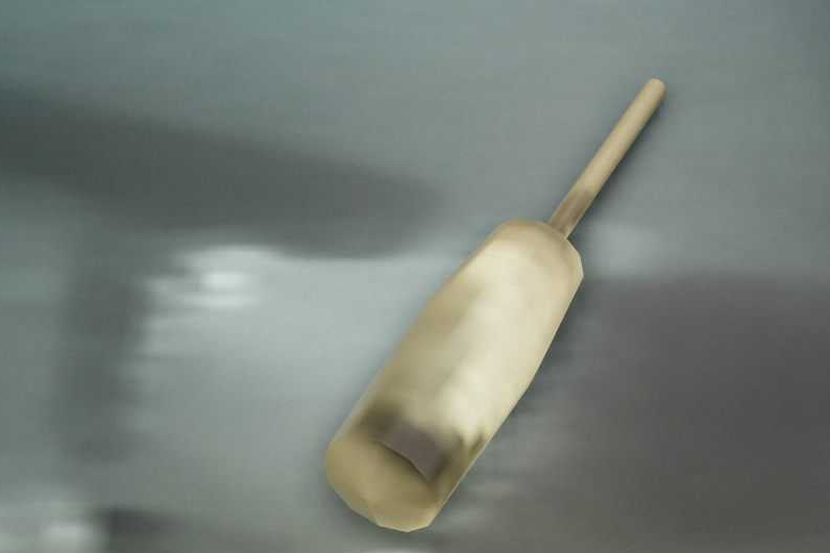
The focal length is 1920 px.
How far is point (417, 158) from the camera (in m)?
0.322
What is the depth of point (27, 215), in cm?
31.5
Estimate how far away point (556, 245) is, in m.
0.290
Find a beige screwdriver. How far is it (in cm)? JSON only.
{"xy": [390, 467], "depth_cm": 26.1}
